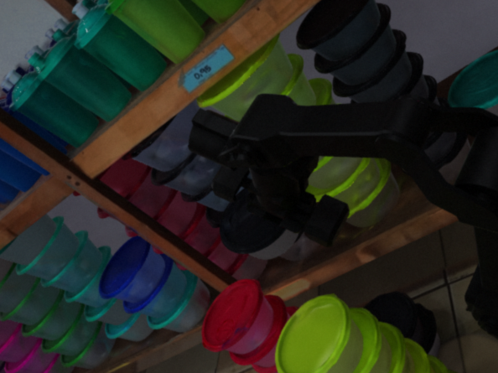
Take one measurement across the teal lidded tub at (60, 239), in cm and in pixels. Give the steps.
Actual span ≈ 13.7 cm
Opposite edges: (33, 275), (69, 229)
Span in the image = √((69 − 33)² + (275 − 229)²) = 58 px
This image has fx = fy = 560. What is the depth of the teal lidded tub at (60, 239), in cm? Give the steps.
Distance = focal length × actual span / span in the image = 560 × 13.7 / 58 = 132.3 cm
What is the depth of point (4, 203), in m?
1.168
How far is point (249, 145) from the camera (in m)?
0.582
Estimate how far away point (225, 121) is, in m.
0.653
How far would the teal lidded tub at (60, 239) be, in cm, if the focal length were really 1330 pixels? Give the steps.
Distance = focal length × actual span / span in the image = 1330 × 13.7 / 58 = 314.2 cm
